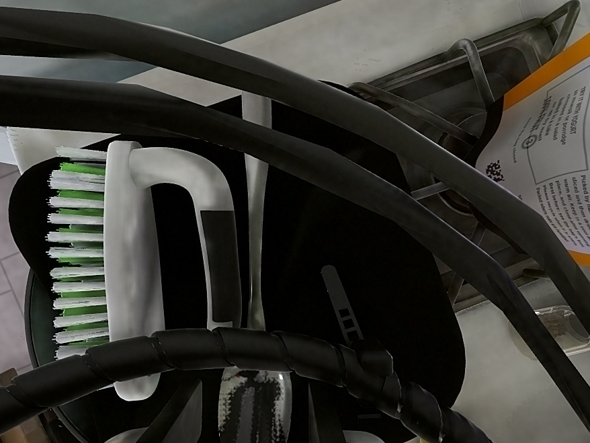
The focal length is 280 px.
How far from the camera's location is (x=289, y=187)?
0.419 ft

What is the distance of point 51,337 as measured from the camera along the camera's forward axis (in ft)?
0.450

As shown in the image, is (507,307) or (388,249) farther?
(388,249)

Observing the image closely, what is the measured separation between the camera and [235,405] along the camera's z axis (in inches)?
5.00

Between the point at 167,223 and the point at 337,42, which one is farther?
the point at 337,42

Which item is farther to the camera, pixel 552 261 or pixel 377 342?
pixel 377 342

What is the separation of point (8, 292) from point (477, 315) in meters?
1.580

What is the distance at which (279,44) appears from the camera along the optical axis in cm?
24.6

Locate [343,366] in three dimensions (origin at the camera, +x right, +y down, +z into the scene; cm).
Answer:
(1.5, 4.4, 8.6)

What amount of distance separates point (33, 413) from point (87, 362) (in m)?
0.016

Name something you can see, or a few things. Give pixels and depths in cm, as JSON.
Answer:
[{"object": "metal spoon", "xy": [262, 417], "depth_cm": 12.6}, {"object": "stove grate", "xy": [461, 44], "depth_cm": 23.3}]

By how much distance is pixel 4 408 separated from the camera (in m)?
0.068

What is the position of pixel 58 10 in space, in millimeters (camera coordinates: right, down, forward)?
(-166, -148, 196)

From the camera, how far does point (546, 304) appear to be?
10.30 inches

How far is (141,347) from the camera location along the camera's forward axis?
0.081m

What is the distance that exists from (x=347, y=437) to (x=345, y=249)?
0.071 m

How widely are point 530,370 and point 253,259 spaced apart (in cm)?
29.5

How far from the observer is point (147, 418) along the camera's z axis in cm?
12.9
